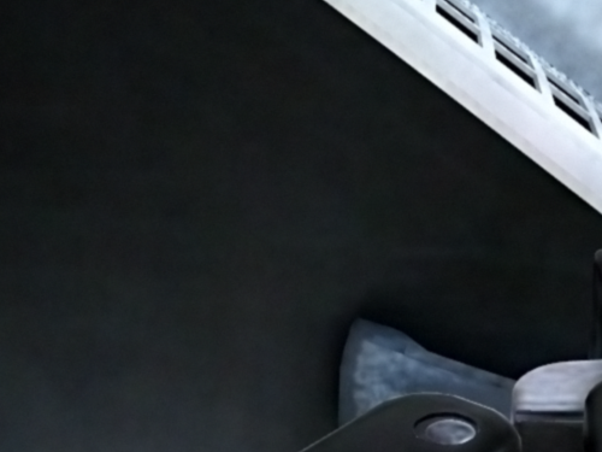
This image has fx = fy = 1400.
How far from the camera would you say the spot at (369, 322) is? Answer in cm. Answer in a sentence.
Looking through the camera, the spot at (369, 322) is about 36.1 centimeters away.
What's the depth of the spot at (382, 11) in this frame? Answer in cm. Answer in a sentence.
Seen from the camera, the spot at (382, 11) lies at a depth of 23.7 centimeters.
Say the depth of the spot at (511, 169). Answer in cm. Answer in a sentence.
In this image, the depth of the spot at (511, 169) is roughly 35.8 centimeters.
